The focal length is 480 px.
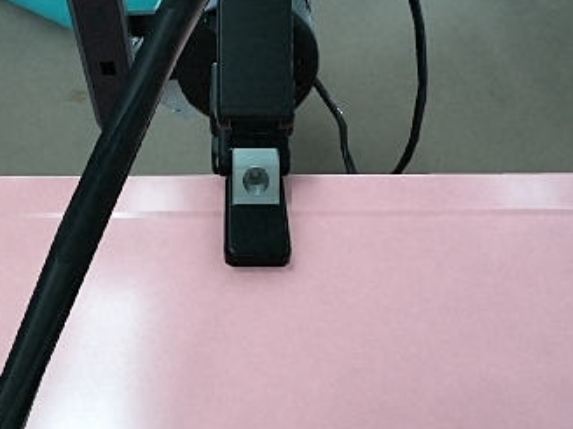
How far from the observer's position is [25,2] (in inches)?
24.09

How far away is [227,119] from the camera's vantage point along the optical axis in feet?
0.546

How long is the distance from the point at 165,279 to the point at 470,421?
93 mm

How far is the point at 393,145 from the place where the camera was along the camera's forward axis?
0.530 meters

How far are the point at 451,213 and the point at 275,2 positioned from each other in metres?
0.098

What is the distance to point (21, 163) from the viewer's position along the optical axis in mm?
470

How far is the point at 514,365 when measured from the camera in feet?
0.477

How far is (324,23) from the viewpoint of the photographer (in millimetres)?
652

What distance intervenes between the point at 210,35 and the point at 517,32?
0.573m

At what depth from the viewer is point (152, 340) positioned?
13.8 cm

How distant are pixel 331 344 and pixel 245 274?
34 mm

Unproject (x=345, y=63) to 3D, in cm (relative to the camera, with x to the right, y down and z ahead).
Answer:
(6.9, -18.7, 60.5)

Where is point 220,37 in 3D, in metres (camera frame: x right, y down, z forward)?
(-0.024, -0.063, 0.168)

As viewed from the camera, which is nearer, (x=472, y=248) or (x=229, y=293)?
(x=229, y=293)

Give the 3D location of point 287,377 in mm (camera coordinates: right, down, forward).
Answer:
(-1, 45, 135)

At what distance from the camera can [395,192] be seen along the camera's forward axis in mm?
186

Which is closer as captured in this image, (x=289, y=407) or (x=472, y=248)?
(x=289, y=407)

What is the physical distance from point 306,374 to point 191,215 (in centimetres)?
6.7

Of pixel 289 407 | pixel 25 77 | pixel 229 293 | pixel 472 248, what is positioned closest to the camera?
pixel 289 407

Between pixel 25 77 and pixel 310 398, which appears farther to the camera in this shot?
pixel 25 77

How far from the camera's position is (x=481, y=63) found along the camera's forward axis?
2.047 ft

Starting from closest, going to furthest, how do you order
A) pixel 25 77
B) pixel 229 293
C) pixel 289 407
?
pixel 289 407, pixel 229 293, pixel 25 77
